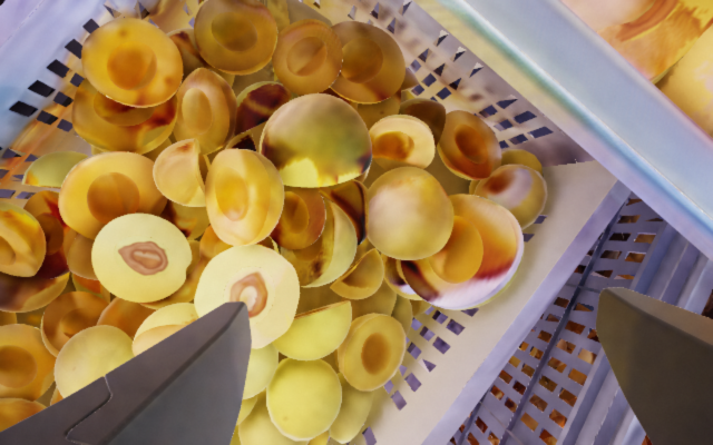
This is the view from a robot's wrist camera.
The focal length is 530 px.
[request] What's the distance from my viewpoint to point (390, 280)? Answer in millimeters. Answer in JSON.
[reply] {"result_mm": 417}
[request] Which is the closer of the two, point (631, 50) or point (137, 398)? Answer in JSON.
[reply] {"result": "point (137, 398)"}
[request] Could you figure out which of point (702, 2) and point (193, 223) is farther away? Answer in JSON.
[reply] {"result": "point (193, 223)"}
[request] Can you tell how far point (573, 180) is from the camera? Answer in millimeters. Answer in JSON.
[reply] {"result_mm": 395}
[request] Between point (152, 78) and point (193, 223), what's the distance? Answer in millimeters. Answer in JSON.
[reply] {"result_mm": 108}
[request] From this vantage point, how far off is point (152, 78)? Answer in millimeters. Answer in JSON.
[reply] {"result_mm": 367}
